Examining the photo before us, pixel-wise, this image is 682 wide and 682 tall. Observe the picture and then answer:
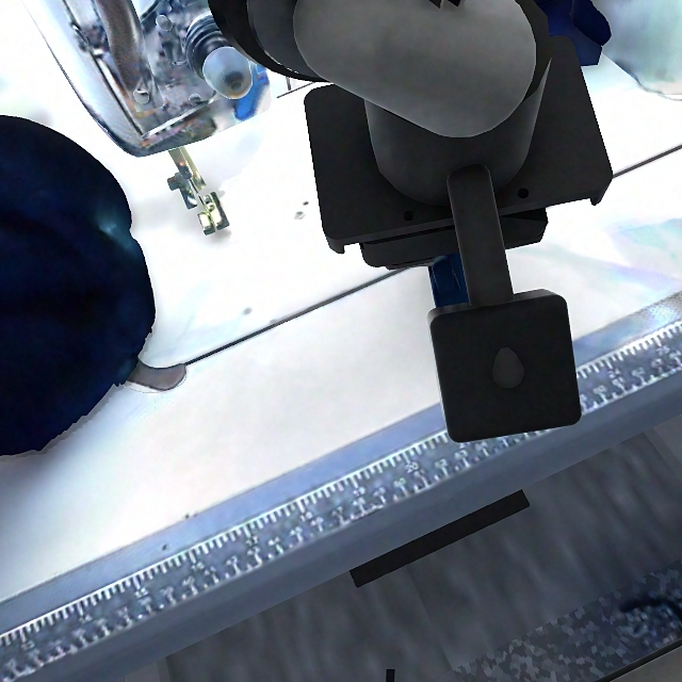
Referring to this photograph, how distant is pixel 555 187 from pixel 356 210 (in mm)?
69

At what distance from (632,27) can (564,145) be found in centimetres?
22.0

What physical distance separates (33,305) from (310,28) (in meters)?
0.31

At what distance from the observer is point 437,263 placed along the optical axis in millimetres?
308

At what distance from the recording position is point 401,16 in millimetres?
128

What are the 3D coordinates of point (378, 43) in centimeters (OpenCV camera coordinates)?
(0.7, -5.9, 12.7)

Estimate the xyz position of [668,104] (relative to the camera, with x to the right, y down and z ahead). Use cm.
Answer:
(19.6, -14.1, 38.6)

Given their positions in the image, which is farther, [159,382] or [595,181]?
[159,382]

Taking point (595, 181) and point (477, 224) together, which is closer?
point (477, 224)

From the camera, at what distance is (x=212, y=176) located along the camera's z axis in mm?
422

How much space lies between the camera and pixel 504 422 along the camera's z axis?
20.0 centimetres

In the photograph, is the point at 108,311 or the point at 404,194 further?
the point at 108,311

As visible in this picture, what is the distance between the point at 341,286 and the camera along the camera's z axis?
35.7cm

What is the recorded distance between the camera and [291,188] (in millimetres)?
404

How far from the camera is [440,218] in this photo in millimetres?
225

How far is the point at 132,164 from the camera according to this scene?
1.451 ft

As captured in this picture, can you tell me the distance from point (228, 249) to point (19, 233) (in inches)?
5.44
